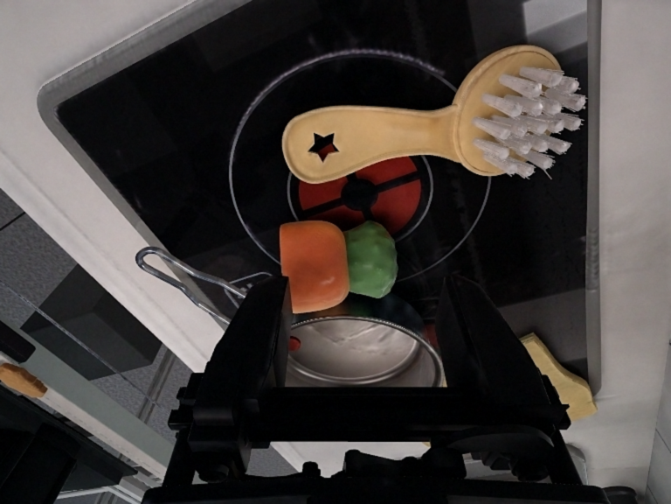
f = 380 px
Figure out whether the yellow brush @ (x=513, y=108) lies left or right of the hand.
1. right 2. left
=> 1
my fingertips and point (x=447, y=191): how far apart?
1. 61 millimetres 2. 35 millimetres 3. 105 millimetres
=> 1
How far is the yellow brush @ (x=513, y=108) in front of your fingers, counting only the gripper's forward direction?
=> 14 millimetres
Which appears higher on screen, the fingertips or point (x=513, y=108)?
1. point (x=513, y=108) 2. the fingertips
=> 1
